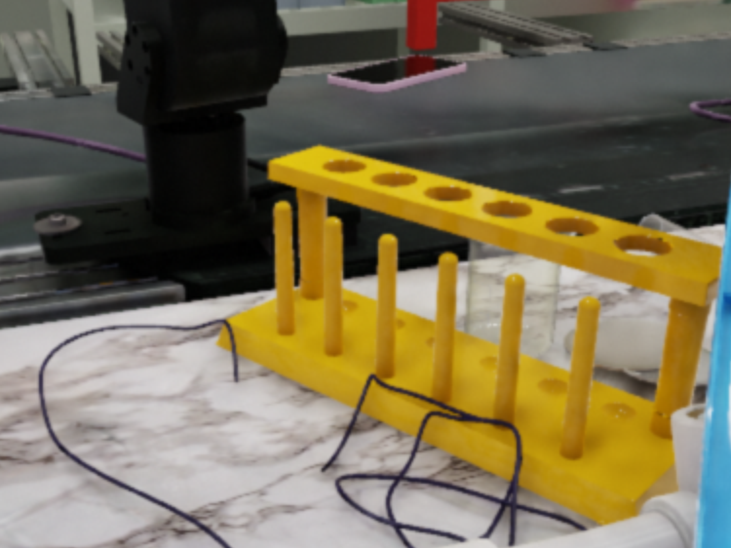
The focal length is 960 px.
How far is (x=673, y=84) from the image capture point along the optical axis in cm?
106.8

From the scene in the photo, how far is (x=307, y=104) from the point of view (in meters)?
0.985

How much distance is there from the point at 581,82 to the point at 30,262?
0.682 m

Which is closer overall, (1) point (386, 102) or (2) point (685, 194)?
(2) point (685, 194)

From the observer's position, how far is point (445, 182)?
1.500 ft

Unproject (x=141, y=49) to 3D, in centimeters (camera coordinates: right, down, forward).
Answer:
(-12.3, -12.2, 52.6)

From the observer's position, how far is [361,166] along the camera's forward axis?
1.600ft

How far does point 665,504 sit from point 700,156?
54.9cm

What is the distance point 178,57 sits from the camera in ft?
1.687

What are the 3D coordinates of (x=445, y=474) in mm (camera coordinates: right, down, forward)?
(33, 84, 397)

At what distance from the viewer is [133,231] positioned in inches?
22.71

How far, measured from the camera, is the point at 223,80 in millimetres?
538

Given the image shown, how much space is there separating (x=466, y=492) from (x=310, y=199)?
18.5cm

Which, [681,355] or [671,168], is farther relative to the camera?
[671,168]

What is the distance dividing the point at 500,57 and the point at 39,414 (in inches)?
35.86

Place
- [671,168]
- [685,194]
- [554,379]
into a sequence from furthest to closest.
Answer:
[671,168] → [685,194] → [554,379]

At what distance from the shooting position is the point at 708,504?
10.80 inches
